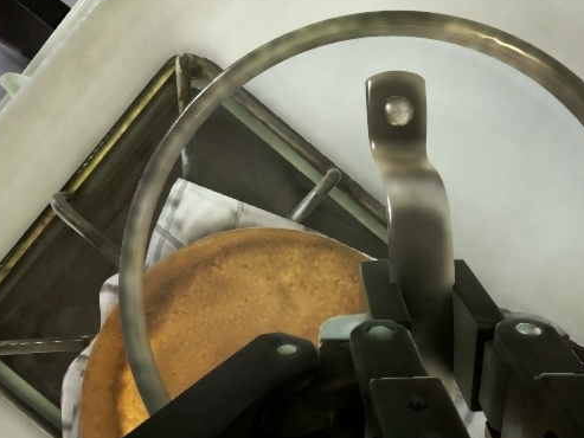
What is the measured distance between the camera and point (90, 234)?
0.32 m

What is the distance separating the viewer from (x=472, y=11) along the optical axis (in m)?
0.35

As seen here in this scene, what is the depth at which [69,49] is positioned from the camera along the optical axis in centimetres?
34.5

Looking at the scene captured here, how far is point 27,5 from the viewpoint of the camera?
1129 millimetres

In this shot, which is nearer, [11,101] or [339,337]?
[339,337]

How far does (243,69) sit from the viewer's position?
186mm

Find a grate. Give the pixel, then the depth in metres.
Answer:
(55, 205), 0.322 metres

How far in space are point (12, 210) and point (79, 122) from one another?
0.06 m

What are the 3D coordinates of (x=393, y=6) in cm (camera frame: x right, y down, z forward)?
(5.7, -11.9, 35.5)

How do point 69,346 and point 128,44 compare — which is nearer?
point 69,346

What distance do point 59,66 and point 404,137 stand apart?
9.37 inches

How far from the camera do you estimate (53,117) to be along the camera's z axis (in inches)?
13.93

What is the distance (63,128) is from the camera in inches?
14.02

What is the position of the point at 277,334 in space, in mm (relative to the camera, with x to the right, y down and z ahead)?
(-3, 22, 121)

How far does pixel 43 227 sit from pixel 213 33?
144 mm

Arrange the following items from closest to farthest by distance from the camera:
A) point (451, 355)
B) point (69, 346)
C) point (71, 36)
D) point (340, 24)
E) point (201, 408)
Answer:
point (201, 408) < point (451, 355) < point (340, 24) < point (69, 346) < point (71, 36)

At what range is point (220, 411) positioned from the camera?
3.87 inches

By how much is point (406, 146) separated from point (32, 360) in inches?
11.47
